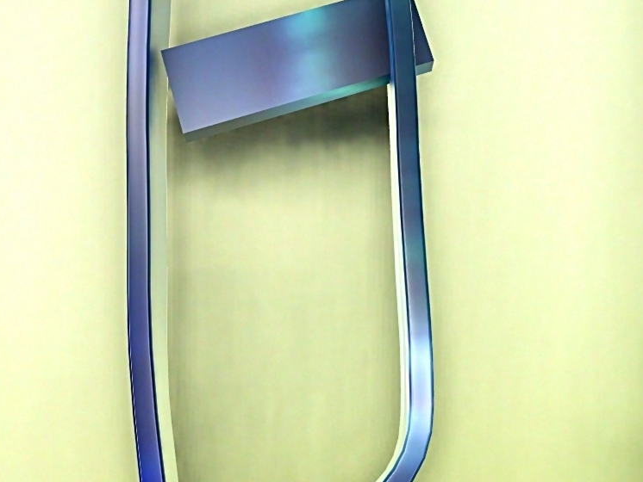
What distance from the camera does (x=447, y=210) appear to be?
0.209 meters

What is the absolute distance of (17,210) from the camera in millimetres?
209

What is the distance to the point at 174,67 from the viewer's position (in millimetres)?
190

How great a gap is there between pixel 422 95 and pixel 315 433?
7.6cm

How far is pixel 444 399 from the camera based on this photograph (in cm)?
19.9

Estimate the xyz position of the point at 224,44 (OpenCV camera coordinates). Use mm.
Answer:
(-18, -38, 192)

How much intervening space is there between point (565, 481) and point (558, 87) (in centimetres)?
8.4

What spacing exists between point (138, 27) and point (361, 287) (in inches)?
2.66

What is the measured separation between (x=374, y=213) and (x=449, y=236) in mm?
17

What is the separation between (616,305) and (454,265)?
0.035m

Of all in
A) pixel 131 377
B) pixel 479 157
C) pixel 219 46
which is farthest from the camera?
pixel 479 157

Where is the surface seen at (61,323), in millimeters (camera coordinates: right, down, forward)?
(-53, 17, 203)

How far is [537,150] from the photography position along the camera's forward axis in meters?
0.213

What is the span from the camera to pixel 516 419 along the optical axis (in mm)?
198

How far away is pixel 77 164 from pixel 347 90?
0.061 metres

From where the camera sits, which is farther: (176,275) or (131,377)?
(176,275)

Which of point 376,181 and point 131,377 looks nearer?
point 131,377

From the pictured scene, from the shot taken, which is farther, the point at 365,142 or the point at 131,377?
the point at 365,142

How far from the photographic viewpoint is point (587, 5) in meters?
0.222

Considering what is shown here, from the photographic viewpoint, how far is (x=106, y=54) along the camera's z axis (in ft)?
0.716

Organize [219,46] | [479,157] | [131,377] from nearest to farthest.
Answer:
[131,377], [219,46], [479,157]

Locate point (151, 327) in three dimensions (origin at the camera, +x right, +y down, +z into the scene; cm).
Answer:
(-2.9, 1.5, 17.1)

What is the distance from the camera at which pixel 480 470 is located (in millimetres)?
196
